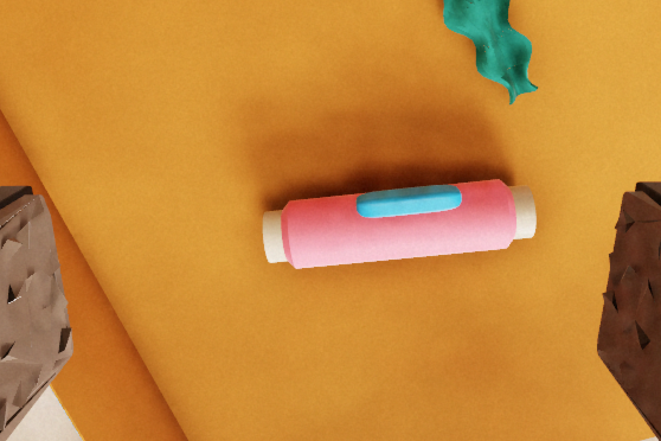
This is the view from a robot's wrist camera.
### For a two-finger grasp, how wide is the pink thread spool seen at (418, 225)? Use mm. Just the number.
16

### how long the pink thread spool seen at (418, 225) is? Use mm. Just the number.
62

